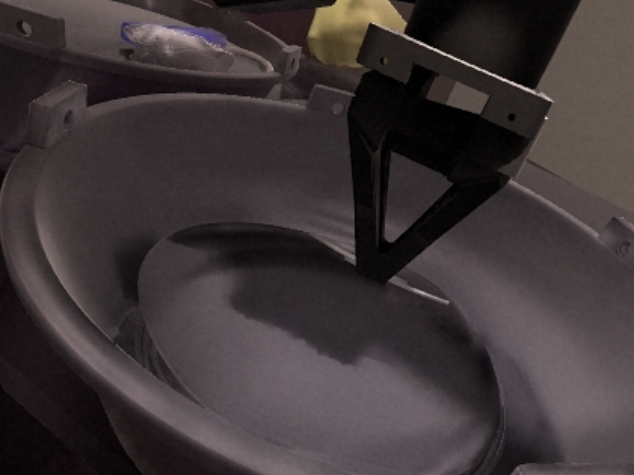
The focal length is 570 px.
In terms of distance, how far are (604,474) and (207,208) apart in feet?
1.142

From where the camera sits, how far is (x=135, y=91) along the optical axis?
1.601 ft

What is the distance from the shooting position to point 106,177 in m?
0.363

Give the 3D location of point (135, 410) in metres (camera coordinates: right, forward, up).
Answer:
(-0.055, 0.180, -0.053)

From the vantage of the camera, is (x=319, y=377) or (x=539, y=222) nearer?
(x=319, y=377)

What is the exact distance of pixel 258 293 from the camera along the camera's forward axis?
317 millimetres

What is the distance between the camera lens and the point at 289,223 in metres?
0.505

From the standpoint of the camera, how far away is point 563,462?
1.091 feet

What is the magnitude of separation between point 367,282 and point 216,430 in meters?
0.210

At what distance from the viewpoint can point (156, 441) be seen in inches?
8.87

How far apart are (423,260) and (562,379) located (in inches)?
6.29

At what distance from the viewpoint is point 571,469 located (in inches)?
6.78

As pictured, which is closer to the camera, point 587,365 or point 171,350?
point 171,350

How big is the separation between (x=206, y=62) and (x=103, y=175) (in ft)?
0.724

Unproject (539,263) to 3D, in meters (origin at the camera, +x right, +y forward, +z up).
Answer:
(0.179, 0.449, -0.021)

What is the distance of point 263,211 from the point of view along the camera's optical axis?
19.37 inches

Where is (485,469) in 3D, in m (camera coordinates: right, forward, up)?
(0.100, 0.333, -0.138)

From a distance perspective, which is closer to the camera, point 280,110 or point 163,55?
point 280,110

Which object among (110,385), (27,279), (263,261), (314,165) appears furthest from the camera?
(314,165)

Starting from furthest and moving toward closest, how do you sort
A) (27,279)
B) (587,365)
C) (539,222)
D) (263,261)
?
(539,222), (587,365), (263,261), (27,279)

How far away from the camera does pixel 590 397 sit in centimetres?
35.8

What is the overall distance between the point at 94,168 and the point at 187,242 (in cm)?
7.1

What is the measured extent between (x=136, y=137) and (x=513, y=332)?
0.315m
